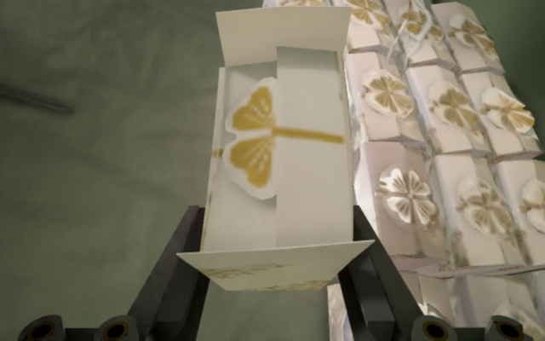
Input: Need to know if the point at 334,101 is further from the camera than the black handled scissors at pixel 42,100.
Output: No.
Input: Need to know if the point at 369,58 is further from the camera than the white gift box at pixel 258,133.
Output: Yes.
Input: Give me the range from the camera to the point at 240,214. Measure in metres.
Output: 0.116m.
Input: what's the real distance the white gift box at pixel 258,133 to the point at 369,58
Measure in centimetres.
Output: 21.3cm.
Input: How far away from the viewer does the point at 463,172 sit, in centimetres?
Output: 26.7cm.
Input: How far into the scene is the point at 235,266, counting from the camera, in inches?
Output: 4.2in.
